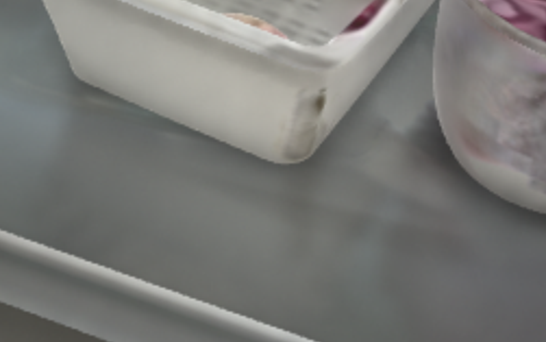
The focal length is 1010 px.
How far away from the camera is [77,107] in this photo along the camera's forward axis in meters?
0.428

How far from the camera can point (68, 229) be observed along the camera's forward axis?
0.378m

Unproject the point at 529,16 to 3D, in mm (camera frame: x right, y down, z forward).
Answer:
(107, -64, 416)

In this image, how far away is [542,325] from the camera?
35.9 cm

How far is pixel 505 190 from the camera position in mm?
397

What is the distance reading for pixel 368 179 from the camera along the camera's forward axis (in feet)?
1.342

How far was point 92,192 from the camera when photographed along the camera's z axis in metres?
0.393

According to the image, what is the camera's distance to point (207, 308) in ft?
1.168

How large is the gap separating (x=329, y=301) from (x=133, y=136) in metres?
0.114

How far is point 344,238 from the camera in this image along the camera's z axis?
38.4 centimetres

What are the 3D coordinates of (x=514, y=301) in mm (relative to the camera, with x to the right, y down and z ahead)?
(89, 48, 367)

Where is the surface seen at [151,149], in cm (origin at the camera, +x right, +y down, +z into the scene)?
(-4.9, -0.9, 41.3)

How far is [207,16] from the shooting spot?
1.176 ft
